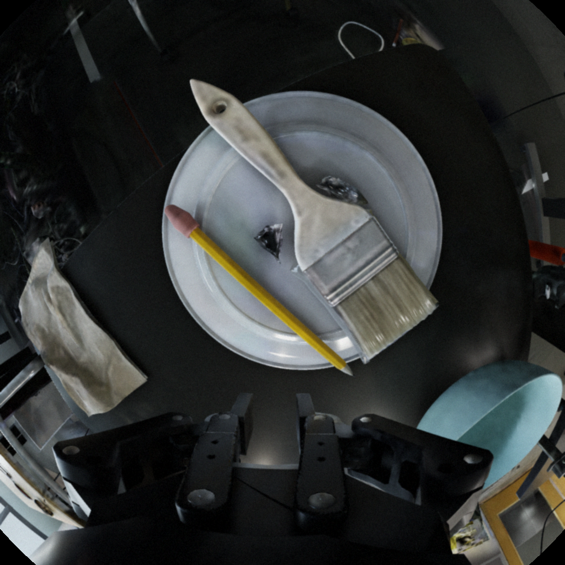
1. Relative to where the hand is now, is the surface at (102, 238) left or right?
Pretty sure it's left.
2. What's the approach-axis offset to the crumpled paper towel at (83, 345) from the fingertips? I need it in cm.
Estimated 4.2 cm.
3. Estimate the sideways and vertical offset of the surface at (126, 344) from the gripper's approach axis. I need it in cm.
The sideways and vertical offset from the gripper's axis to the surface at (126, 344) is 12.6 cm to the left and 2.8 cm up.
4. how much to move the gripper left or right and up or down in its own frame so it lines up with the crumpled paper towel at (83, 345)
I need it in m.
You'd move 0.178 m to the left and 0.021 m up.
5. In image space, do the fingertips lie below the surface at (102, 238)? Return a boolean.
True.
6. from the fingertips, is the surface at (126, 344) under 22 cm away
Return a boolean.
true
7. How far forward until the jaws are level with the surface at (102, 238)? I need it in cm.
Looks like 1.1 cm.
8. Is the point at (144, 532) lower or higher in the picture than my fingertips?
The point at (144, 532) is lower in the picture.
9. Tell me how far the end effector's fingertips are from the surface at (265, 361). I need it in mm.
The surface at (265, 361) is 45 mm away.
